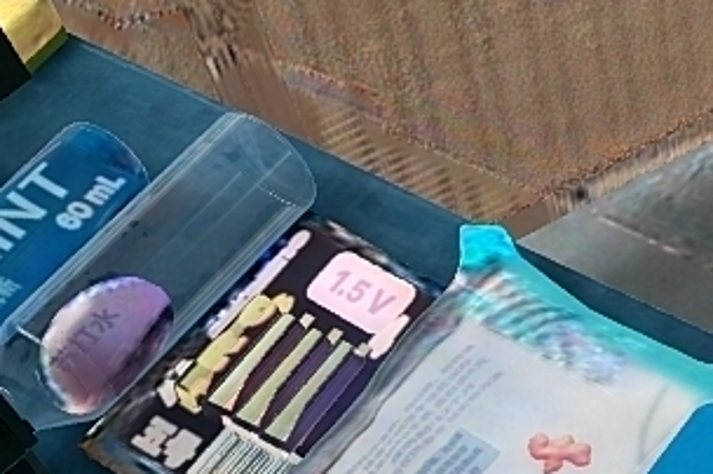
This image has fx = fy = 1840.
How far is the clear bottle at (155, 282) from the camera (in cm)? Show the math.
Physical span ≈ 5.0 cm
Edges: (103, 230), (194, 321)
Span in pixels = √((194 − 103)² + (321 − 230)²) = 129 px
Distance from the camera = focal length × physical span ÷ span in pixels = 1840 × 5.0 ÷ 129 = 71.3 cm
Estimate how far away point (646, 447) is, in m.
0.62
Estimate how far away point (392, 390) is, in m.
0.66
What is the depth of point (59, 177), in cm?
75.5
